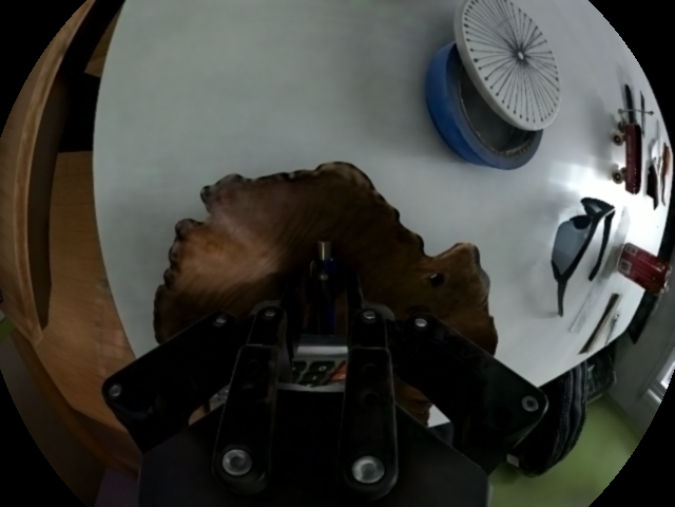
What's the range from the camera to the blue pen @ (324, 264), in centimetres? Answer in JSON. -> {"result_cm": 12.1}
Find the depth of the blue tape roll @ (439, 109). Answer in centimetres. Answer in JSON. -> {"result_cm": 12.1}
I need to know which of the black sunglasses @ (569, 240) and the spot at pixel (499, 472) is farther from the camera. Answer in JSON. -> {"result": "spot at pixel (499, 472)"}
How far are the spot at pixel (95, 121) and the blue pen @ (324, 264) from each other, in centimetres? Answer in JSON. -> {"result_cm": 19.9}
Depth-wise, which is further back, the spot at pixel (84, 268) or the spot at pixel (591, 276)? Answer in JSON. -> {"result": "spot at pixel (84, 268)"}
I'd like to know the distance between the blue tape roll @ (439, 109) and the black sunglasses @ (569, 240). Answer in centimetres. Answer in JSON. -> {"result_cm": 19.0}
